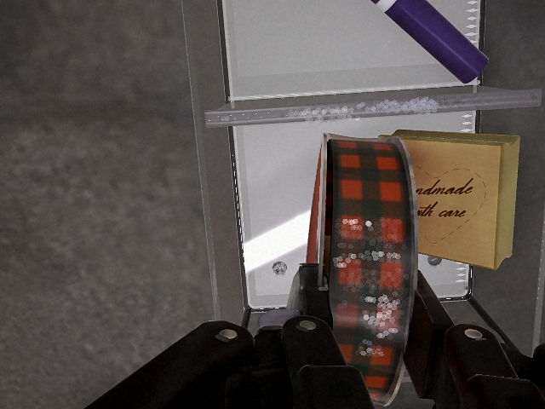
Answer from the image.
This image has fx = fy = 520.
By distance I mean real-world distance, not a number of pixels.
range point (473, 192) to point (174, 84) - 134 mm
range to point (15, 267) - 260 mm
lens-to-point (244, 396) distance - 115 mm
